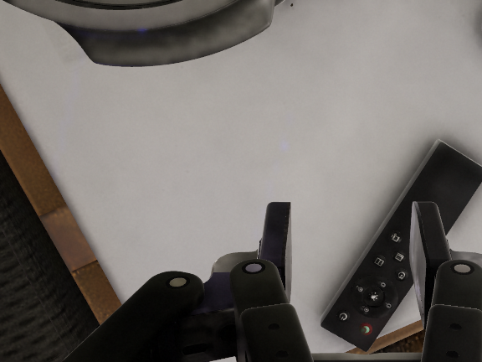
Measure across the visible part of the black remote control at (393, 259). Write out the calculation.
Real span ≈ 15.1 cm
Edges: (341, 338), (463, 154)
Span in the image = √((463 - 341)² + (338 - 154)²) = 221 px
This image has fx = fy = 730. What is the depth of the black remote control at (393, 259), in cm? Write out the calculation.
Depth = focal length × real span / span in the image = 730 × 15.1 / 221 = 49.9 cm
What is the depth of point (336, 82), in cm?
48.3
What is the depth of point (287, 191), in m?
0.498
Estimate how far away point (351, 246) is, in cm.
50.8
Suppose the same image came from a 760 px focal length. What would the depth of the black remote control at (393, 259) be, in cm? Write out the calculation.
Depth = focal length × real span / span in the image = 760 × 15.1 / 221 = 51.9 cm
